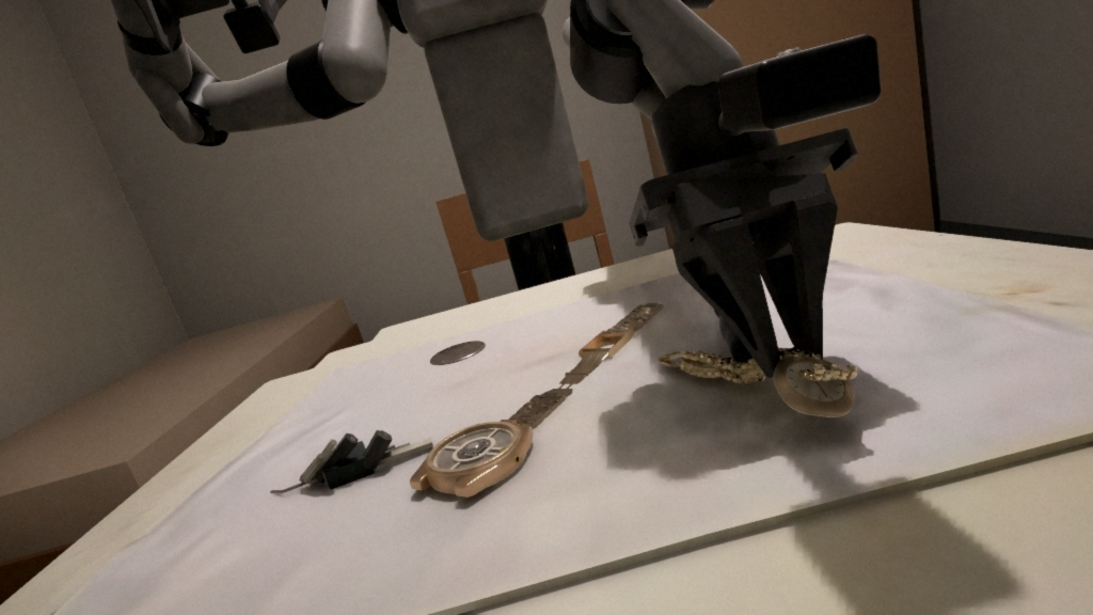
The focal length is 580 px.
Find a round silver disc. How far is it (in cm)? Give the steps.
Pixel: (454, 350)
Endpoints: (430, 362), (484, 343)
Span in pixels = √((484 − 430)² + (362 − 343)²) = 57 px
Physical span ≈ 5.1 cm
Distance = focal length × physical span / span in pixels = 580 × 5.1 / 57 = 51.9 cm
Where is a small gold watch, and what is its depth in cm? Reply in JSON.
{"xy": [824, 391], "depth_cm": 24.8}
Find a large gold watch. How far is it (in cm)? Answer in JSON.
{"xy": [446, 462], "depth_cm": 30.5}
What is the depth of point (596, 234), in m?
1.569
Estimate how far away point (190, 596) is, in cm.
26.4
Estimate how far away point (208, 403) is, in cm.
180.1
